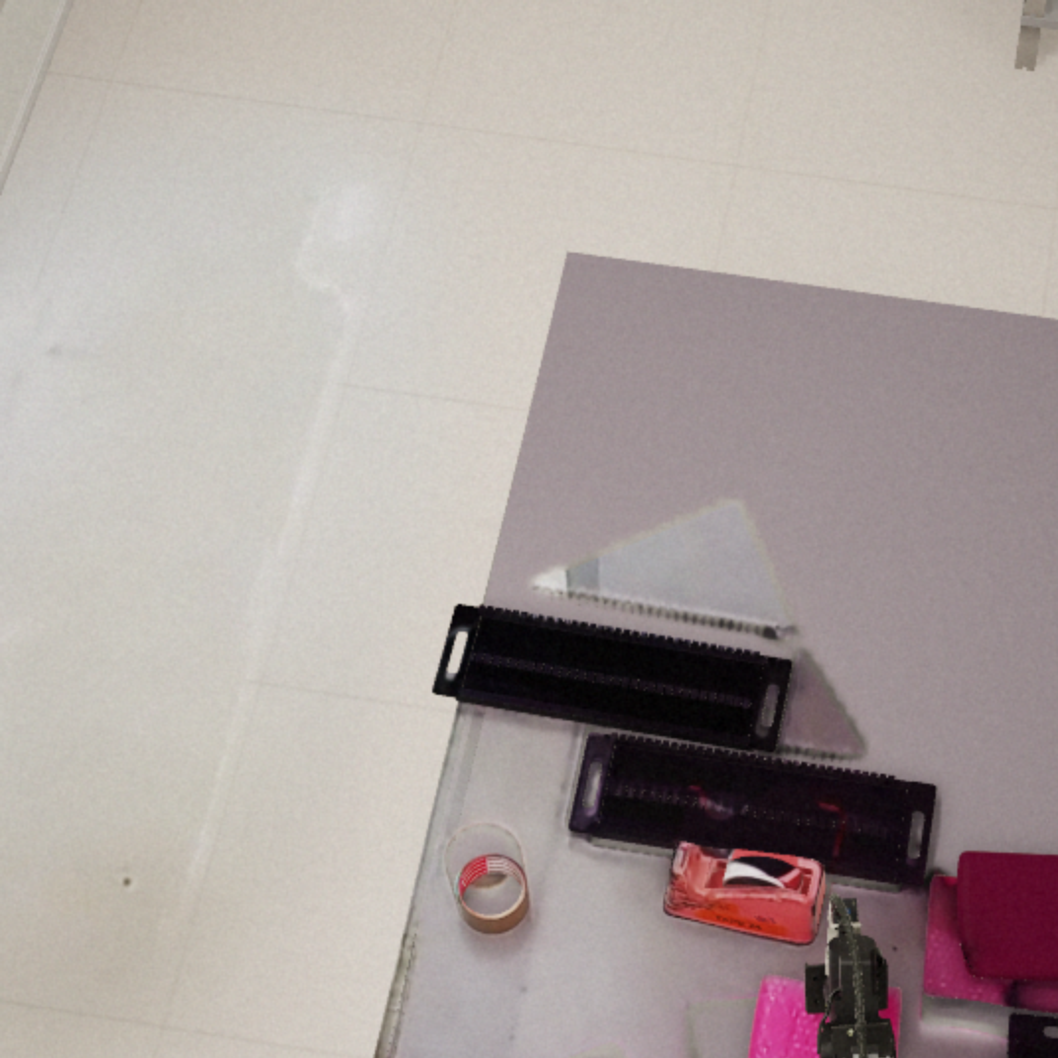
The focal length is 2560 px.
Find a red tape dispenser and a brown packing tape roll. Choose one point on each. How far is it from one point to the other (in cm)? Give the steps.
Red tape dispenser: at (743, 912), depth ≈ 319.4 cm
Brown packing tape roll: at (490, 859), depth ≈ 322.7 cm
Offset across the image ≈ 32.5 cm
Depth offset = 322.7 - 319.4 = 3.3 cm
Straight-line distance = sqrt(offset across the image^2 + depth offset^2) = sqrt(32.5^2 + 3.3^2) = 32.7 cm
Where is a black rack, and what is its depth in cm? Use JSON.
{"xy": [768, 816], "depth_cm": 328.9}
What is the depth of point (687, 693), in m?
3.37
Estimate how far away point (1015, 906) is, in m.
3.20
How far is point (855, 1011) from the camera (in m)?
2.98
